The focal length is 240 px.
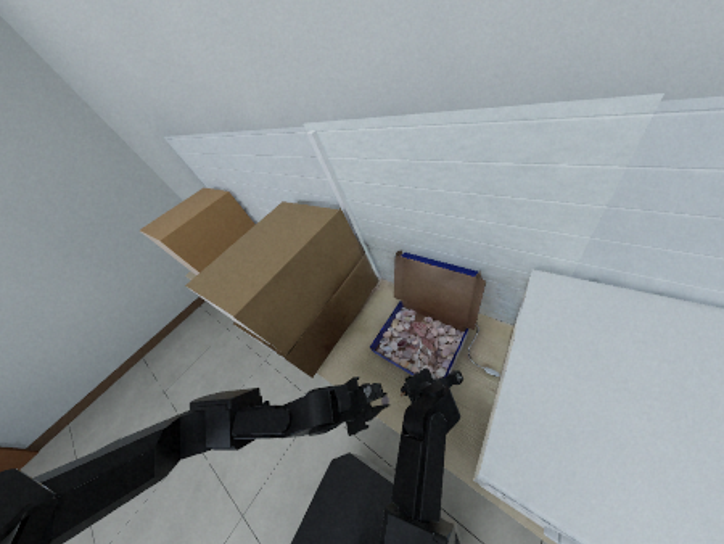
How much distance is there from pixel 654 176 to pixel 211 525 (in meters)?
2.16

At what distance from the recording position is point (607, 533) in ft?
0.92

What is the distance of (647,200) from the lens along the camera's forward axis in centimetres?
33.8

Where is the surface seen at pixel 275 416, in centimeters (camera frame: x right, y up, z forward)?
(-16.0, -28.0, 49.0)

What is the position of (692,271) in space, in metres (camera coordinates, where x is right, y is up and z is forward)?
(0.571, 0.001, 0.365)

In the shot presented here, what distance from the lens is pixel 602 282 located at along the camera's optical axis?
0.48 m

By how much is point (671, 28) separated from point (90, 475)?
0.92 m

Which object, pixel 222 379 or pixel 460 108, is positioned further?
pixel 222 379

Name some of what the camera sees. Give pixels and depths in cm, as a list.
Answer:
- carton (292,237): 79.4 cm
- brown cardboard box (327,327): 88.5 cm

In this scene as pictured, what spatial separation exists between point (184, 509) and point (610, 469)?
2.03 m

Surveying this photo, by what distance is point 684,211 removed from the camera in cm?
32.1

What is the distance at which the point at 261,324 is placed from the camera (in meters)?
0.70

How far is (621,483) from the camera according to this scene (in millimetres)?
299

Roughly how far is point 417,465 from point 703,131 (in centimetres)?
61.3

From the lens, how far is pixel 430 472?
15.57 inches

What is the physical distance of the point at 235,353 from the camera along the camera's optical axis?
6.774 feet

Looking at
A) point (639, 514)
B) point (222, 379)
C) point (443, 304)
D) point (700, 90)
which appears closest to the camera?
point (700, 90)

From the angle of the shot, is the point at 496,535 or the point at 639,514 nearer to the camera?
the point at 639,514
